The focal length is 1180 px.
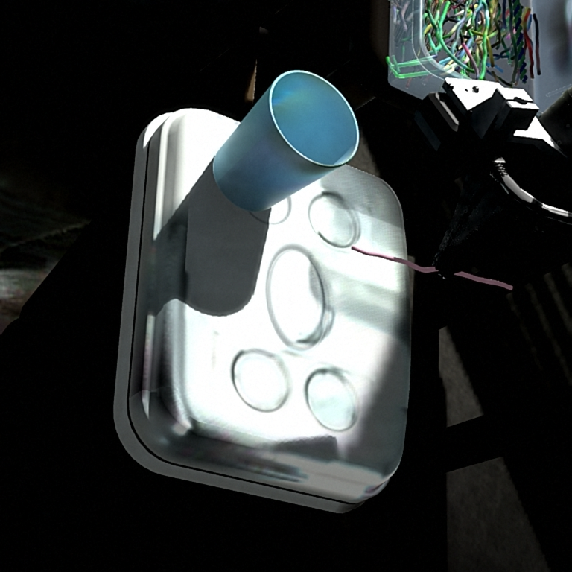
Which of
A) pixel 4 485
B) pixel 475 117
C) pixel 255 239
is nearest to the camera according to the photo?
pixel 475 117

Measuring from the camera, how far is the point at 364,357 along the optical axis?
0.85 meters

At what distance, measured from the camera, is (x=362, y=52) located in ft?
3.08

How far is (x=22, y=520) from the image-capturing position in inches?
37.94

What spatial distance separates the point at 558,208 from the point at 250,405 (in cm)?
24.2

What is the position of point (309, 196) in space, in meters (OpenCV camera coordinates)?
(0.018, -0.066, 0.885)

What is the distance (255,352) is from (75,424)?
16.1cm

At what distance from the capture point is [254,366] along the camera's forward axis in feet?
2.61

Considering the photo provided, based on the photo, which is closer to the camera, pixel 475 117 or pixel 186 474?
pixel 475 117

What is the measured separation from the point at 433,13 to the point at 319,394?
0.35 m

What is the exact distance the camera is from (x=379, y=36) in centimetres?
93.8

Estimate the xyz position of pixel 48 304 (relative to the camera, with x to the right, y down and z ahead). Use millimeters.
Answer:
(-205, 16, 1018)

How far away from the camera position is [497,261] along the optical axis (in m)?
1.26

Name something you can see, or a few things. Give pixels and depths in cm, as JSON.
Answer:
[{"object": "pink wire", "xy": [360, 250], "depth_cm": 72.1}, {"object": "light blue plastic cup", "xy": [311, 131], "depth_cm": 83.7}]

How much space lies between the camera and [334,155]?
0.82 metres

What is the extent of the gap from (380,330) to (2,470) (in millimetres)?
364

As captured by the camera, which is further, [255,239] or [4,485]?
[4,485]

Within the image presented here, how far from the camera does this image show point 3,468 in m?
1.01
